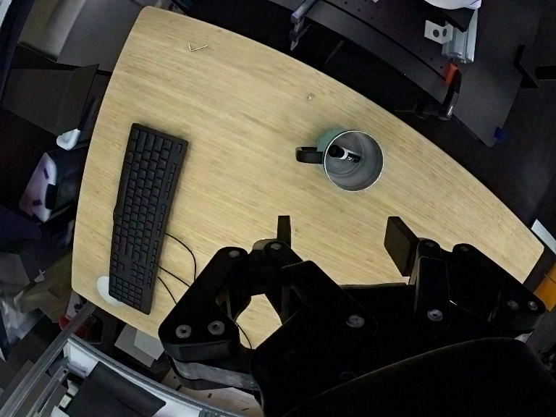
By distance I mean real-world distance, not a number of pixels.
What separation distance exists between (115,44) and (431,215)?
40.01 inches

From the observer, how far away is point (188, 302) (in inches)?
3.25

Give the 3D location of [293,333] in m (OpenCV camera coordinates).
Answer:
(0.005, 0.036, 0.073)

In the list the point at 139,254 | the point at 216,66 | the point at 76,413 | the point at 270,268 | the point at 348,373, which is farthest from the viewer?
the point at 76,413

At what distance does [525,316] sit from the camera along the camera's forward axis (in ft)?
0.204

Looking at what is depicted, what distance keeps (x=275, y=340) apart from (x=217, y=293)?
0.028 metres

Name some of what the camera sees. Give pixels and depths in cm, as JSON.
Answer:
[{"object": "black keyboard", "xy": [137, 194], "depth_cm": 48.7}, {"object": "teal mug", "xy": [335, 169], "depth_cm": 47.4}]

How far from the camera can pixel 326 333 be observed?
0.073 m

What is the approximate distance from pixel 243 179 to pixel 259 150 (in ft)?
0.207

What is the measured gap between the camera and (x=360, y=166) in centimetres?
45.9

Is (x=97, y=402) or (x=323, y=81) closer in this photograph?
(x=323, y=81)

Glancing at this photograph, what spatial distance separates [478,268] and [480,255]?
10mm

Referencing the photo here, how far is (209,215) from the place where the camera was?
1.709 feet

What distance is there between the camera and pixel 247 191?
504mm

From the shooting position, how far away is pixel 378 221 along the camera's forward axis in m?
0.518

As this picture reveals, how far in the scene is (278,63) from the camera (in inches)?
16.82

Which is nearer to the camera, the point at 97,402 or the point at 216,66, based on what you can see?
the point at 216,66

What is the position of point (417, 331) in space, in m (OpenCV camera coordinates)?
(0.041, 0.036, 0.066)
